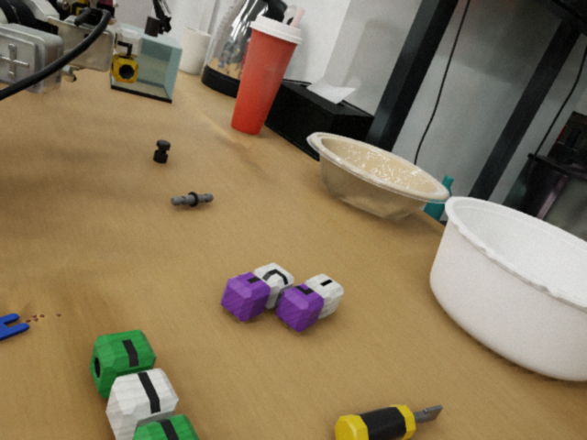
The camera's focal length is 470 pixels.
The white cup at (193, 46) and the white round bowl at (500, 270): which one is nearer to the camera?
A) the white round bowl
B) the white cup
A
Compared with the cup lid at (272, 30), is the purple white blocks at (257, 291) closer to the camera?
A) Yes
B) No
A
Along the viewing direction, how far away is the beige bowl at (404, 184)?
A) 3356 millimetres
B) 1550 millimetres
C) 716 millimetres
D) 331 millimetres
C
